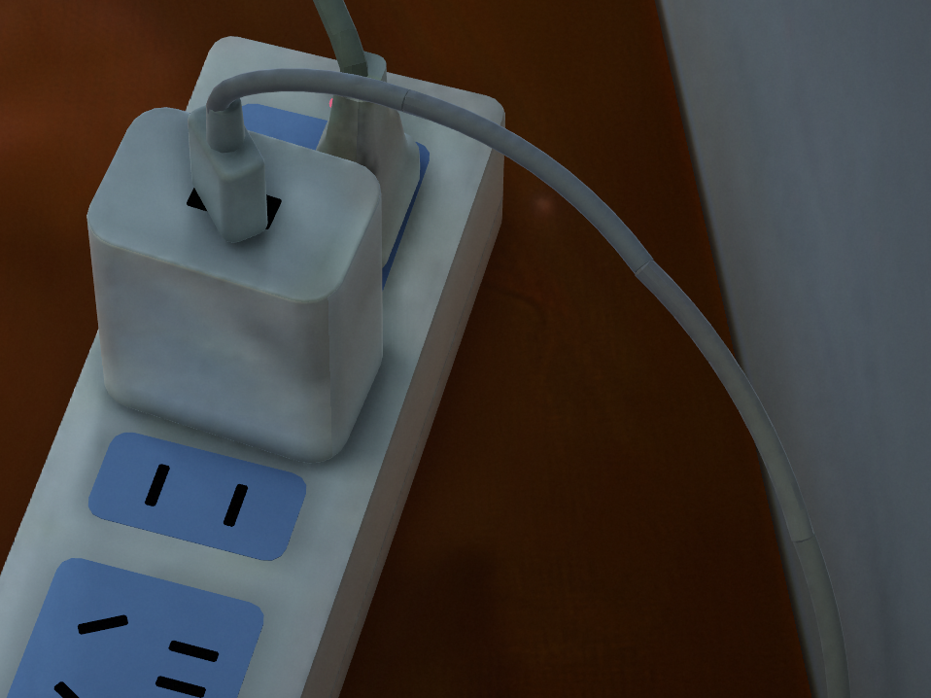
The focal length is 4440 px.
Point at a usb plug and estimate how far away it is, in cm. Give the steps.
Pixel: (229, 176)
Edge pixels: (202, 106), (253, 236)
Apparent size = √((253 − 202)² + (236 − 106)²) = 140 px
True size ≈ 2.1 cm
Depth = focal length × true size / apparent size = 4440 × 2.1 / 140 = 66.6 cm
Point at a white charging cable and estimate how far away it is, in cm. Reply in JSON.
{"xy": [696, 319], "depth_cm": 61.1}
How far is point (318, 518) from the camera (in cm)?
68.2
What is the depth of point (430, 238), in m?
0.711
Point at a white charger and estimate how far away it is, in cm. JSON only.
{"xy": [296, 287], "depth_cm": 65.1}
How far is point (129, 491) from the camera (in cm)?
68.5
